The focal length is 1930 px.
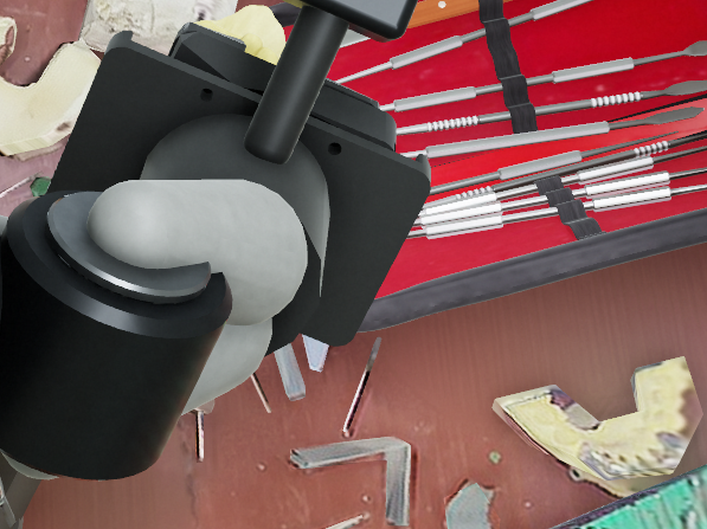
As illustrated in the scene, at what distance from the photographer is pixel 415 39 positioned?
77.6 cm

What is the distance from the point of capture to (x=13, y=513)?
677 millimetres

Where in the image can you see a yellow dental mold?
[548,427]

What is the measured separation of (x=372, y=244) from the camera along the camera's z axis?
1.875ft

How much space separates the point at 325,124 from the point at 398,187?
0.093ft

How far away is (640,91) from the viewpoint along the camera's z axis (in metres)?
0.77

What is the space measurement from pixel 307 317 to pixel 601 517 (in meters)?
0.21

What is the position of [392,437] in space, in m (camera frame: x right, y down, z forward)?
(0.014, 0.064, 0.711)

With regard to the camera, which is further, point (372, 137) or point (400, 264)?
point (400, 264)

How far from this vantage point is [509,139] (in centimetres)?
75.4

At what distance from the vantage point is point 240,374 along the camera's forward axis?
0.52 metres

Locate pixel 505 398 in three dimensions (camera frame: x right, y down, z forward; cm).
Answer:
(5.6, 4.9, 71.0)

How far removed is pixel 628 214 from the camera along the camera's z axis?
2.336 feet

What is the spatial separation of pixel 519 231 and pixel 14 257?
0.990 feet

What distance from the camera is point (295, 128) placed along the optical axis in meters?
0.53

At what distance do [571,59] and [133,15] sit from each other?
0.18 metres

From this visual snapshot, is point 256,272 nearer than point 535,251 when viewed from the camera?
Yes

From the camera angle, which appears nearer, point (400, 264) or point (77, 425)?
point (77, 425)
